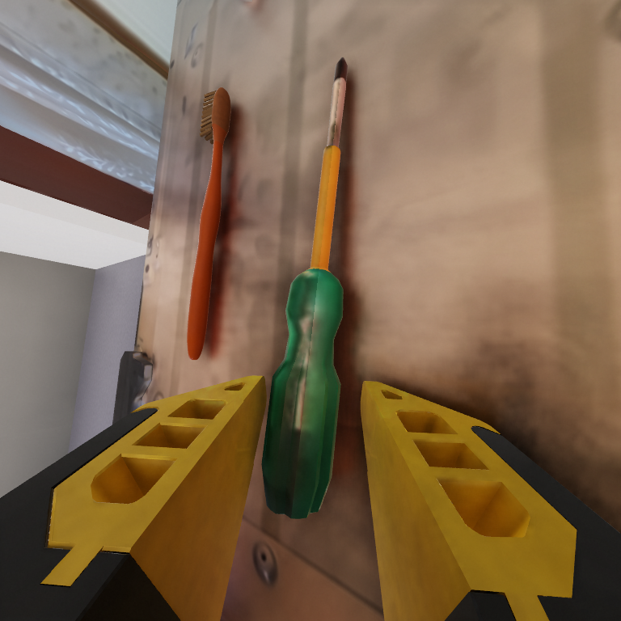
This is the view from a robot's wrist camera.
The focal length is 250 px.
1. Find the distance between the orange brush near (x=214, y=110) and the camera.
16.4 cm
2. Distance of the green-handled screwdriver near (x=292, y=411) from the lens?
8.5 cm
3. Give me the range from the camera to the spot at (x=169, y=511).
3.9 cm
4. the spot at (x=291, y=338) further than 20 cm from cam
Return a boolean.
false
